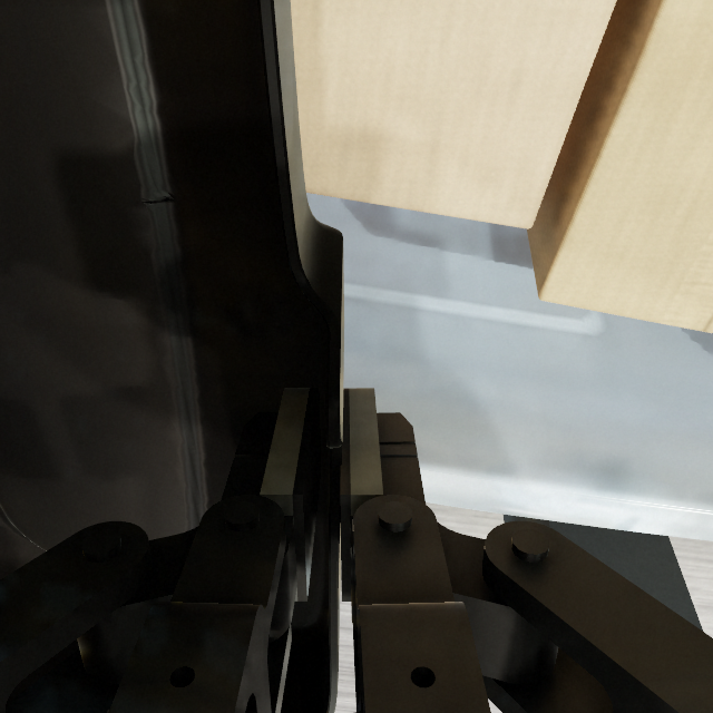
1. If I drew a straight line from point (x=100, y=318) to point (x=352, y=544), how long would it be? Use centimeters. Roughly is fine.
8 centimeters.
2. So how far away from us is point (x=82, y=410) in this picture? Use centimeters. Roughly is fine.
17 centimeters.
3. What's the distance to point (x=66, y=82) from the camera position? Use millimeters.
121 millimeters.
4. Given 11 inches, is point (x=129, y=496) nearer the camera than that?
Yes.
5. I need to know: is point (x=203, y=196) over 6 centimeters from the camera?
Yes.
